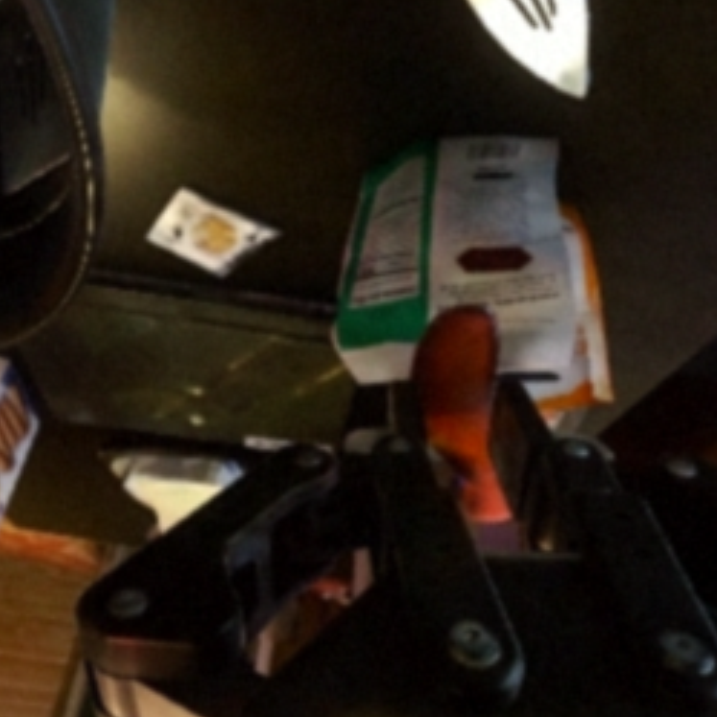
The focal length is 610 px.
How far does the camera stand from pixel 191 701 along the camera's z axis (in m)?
0.07

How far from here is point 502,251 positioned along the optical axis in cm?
39.1

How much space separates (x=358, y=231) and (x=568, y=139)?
164 millimetres

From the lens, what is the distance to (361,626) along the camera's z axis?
0.08m

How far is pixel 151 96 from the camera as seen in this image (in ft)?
1.55

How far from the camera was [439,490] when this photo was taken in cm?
10.1

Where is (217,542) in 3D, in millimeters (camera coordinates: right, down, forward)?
(-22, 30, 91)

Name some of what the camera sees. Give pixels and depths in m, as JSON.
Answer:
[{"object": "small white packet", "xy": [197, 220], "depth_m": 0.555}]

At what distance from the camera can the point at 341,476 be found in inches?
4.78

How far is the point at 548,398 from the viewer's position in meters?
0.41

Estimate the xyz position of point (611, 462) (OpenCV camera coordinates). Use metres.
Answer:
(0.054, 0.025, 0.131)

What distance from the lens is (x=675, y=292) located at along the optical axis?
0.58 m
